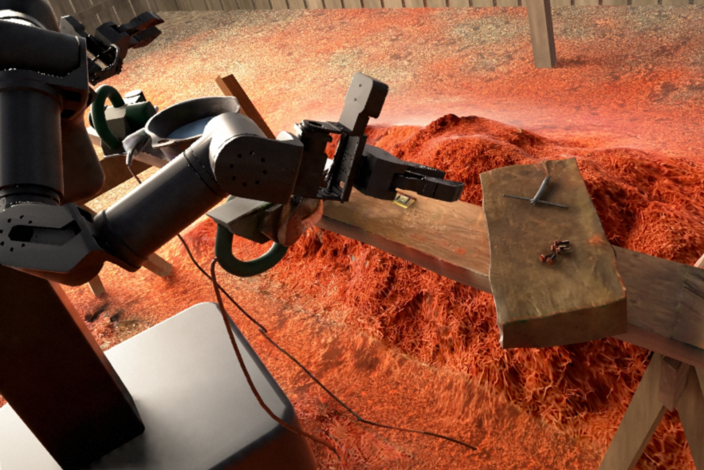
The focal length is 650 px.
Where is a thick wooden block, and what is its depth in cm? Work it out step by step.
Pixel: (548, 309)
Opposite edges: (490, 263), (610, 243)
Span in pixels = sqrt((610 - 490)^2 + (263 - 243)^2) = 122 px
Real span: about 18.4 cm
Depth = focal length * real span / span in pixels = 650 * 18.4 / 122 = 98.0 cm
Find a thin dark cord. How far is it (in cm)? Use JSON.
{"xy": [261, 328], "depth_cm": 168.6}
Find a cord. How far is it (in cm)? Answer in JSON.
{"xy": [248, 376], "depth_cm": 126.1}
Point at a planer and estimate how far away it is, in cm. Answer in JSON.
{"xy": [112, 132], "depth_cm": 173.4}
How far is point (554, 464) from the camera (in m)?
1.61
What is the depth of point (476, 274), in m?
1.11
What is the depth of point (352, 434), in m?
1.76
